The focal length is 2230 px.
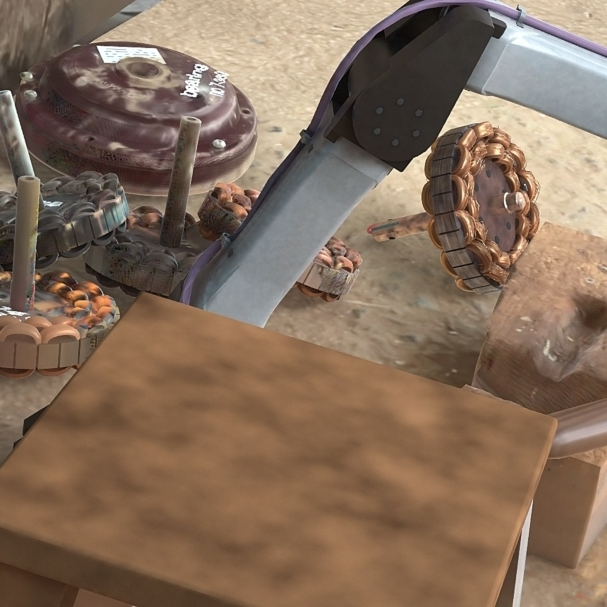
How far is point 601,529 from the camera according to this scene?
6.158 feet

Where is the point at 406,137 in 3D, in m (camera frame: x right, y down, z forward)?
(0.073, -0.117, 1.577)

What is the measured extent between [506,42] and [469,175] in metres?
0.578

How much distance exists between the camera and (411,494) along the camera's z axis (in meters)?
1.280

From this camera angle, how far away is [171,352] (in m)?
1.371

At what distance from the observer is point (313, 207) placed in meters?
1.627

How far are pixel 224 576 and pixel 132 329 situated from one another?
0.257 metres

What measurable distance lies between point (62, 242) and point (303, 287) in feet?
0.748

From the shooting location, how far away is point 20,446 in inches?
49.03

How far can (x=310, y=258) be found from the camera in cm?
165.1

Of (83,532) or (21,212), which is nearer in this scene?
(83,532)

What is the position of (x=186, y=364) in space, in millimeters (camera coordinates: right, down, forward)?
(-71, 37, 1361)

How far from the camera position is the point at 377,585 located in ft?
3.913

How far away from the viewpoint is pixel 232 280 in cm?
165.6

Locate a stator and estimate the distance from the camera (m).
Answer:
(463, 190), 2.109 m

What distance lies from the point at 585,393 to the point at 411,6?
0.445 meters

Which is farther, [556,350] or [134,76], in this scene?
[134,76]

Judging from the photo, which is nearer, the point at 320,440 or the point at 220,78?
the point at 320,440
